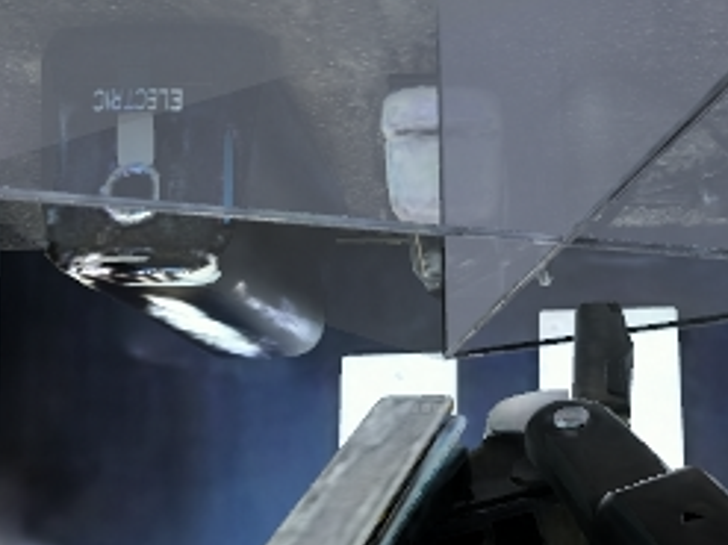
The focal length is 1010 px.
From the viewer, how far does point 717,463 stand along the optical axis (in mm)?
571

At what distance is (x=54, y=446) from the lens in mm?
663

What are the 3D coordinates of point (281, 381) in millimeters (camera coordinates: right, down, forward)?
(-48, 68, 644)

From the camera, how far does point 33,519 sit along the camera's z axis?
65.2 centimetres

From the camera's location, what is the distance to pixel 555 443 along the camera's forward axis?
0.115 meters

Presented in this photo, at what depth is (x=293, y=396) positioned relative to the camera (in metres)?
0.640

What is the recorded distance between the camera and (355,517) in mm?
100

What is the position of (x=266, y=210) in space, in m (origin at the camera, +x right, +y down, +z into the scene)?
(-0.015, -0.010, 0.178)

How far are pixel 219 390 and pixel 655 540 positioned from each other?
57.6 centimetres

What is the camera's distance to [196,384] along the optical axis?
0.656 m

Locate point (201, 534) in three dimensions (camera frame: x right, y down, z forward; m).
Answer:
(-0.092, 0.156, 0.627)

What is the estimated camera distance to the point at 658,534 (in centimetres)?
8.9

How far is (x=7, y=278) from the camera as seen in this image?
2.307ft
